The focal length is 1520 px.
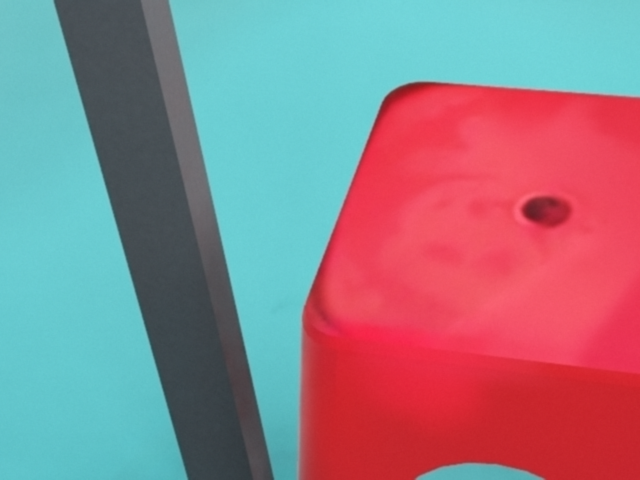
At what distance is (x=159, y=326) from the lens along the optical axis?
1140mm

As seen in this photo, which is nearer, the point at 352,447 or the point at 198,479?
the point at 352,447

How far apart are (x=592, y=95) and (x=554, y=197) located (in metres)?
0.110

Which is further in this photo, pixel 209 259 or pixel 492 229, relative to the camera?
pixel 209 259

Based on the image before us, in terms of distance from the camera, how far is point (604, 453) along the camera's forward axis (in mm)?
886

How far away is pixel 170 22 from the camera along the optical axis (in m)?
1.008

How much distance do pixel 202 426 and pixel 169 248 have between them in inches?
7.70

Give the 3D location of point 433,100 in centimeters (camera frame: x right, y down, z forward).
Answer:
(7.8, -9.6, 104.5)

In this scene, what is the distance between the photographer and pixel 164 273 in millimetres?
1101

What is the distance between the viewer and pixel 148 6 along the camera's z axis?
956 millimetres

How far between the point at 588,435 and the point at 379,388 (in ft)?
0.413

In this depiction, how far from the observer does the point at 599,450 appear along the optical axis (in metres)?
0.886

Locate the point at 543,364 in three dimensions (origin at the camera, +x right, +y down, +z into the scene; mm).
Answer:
(127, 71, 860)

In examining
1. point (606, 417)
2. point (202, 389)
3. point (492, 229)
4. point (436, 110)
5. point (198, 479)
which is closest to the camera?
point (606, 417)

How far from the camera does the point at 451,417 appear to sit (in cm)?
90.4

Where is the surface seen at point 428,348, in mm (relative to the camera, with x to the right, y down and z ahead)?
(63, 63, 878)

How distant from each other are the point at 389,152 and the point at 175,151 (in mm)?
144

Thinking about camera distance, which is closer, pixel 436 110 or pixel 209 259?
pixel 436 110

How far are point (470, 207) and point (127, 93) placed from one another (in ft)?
0.772

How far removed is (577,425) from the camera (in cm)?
87.9

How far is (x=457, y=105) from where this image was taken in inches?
40.85

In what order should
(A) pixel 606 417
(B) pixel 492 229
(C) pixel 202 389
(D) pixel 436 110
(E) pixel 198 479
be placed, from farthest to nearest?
(E) pixel 198 479, (C) pixel 202 389, (D) pixel 436 110, (B) pixel 492 229, (A) pixel 606 417

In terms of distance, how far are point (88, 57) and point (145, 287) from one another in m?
0.207
